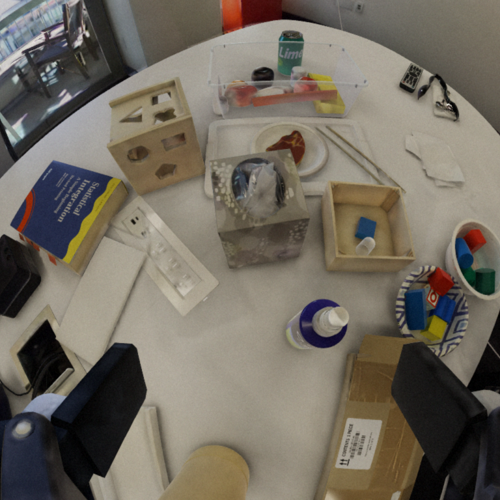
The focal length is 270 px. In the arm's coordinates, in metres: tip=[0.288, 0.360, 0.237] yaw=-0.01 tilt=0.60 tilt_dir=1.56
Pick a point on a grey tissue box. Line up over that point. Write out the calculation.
Grey tissue box: at (260, 196)
Spot straight below the gripper: (262, 353)
Error right in the picture ~ -0.004 m
Error up in the picture ~ 0.175 m
Picture right, in the arm's axes = (cos(yaw), sin(yaw)) = (cos(-0.01), sin(-0.01)) = (1.000, -0.010)
Picture up, in the arm's axes = (-sin(yaw), cos(yaw)) = (0.010, 1.000)
Move = error right * picture right + error up * picture up = -0.004 * (1.000, -0.010) + 0.175 * (0.010, 1.000) = (-0.002, 0.175) m
Goal = tip + move = (0.288, 0.360) + (-0.002, 0.175) = (0.286, 0.535) m
Length of the move = sqrt((-0.002)**2 + 0.175**2) = 0.175 m
Lined up before the move (within 0.02 m)? 0.175 >= 0.02, so no
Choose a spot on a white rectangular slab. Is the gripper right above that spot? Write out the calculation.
White rectangular slab: at (111, 275)
Spot straight below the gripper: (262, 353)
Error right in the picture ~ -0.253 m
Error up in the picture ~ 0.110 m
Picture right, in the arm's axes = (cos(yaw), sin(yaw)) = (cos(-0.01), sin(-0.01)) = (1.000, -0.010)
Picture up, in the arm's axes = (-sin(yaw), cos(yaw)) = (0.010, 1.000)
Move = error right * picture right + error up * picture up = -0.253 * (1.000, -0.010) + 0.110 * (0.010, 1.000) = (-0.252, 0.113) m
Goal = tip + move = (0.288, 0.360) + (-0.252, 0.113) = (0.036, 0.473) m
Length of the move = sqrt((-0.252)**2 + 0.113**2) = 0.276 m
Lined up (within 0.02 m)? 0.276 >= 0.02, so no
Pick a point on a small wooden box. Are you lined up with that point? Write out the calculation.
Small wooden box: at (342, 241)
Spot straight below the gripper: (262, 353)
Error right in the picture ~ 0.133 m
Error up in the picture ~ 0.175 m
Picture right, in the arm's axes = (cos(yaw), sin(yaw)) = (cos(-0.01), sin(-0.01)) = (1.000, -0.010)
Picture up, in the arm's axes = (-sin(yaw), cos(yaw)) = (0.010, 1.000)
Move = error right * picture right + error up * picture up = 0.133 * (1.000, -0.010) + 0.175 * (0.010, 1.000) = (0.135, 0.174) m
Goal = tip + move = (0.288, 0.360) + (0.135, 0.174) = (0.423, 0.534) m
Length of the move = sqrt(0.135**2 + 0.174**2) = 0.220 m
Lined up (within 0.02 m)? 0.220 >= 0.02, so no
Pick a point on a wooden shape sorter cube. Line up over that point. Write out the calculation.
Wooden shape sorter cube: at (161, 149)
Spot straight below the gripper: (262, 353)
Error right in the picture ~ -0.163 m
Error up in the picture ~ 0.296 m
Picture right, in the arm's axes = (cos(yaw), sin(yaw)) = (cos(-0.01), sin(-0.01)) = (1.000, -0.010)
Picture up, in the arm's axes = (-sin(yaw), cos(yaw)) = (0.010, 1.000)
Move = error right * picture right + error up * picture up = -0.163 * (1.000, -0.010) + 0.296 * (0.010, 1.000) = (-0.160, 0.298) m
Goal = tip + move = (0.288, 0.360) + (-0.160, 0.298) = (0.128, 0.658) m
Length of the move = sqrt((-0.160)**2 + 0.298**2) = 0.338 m
Lined up before the move (within 0.02 m)? 0.338 >= 0.02, so no
